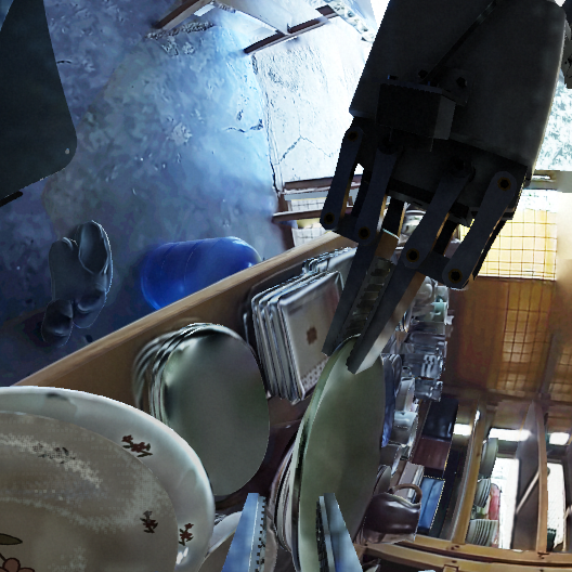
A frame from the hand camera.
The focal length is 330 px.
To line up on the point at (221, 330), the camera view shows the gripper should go up.
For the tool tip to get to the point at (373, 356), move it 4 cm to the right, 7 cm up and 4 cm forward.
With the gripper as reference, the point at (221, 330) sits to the left.
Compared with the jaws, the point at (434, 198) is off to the right.
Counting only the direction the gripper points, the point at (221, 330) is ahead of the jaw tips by 14 cm.
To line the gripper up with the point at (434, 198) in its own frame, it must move 14 cm up.
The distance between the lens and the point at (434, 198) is 12 cm.
